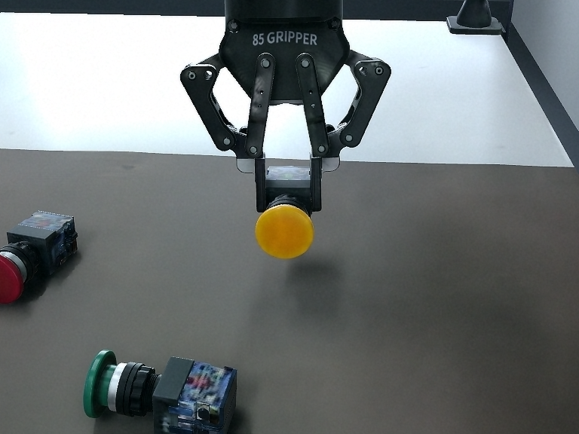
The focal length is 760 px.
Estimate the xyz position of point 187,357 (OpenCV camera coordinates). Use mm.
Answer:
(-64, 87, 476)

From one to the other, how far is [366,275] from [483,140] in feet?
0.90

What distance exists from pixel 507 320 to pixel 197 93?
0.25m

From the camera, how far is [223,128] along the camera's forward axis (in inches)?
19.54

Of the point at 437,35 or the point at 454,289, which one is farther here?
the point at 437,35

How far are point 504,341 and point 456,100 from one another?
0.42 metres

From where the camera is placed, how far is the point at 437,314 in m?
0.51

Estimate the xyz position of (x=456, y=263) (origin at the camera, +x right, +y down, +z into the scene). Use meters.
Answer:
(0.124, 0.034, 0.566)

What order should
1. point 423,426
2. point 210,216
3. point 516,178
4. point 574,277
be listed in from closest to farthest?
1. point 423,426
2. point 574,277
3. point 210,216
4. point 516,178

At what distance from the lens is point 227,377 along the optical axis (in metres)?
0.42

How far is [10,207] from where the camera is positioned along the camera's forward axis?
63.8 cm

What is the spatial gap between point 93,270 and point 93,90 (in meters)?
0.38

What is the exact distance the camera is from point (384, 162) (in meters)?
0.71

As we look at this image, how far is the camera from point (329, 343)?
0.49m

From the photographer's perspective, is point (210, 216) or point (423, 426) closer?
point (423, 426)

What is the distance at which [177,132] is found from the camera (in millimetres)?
776

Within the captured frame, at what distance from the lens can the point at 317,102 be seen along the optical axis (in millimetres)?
489
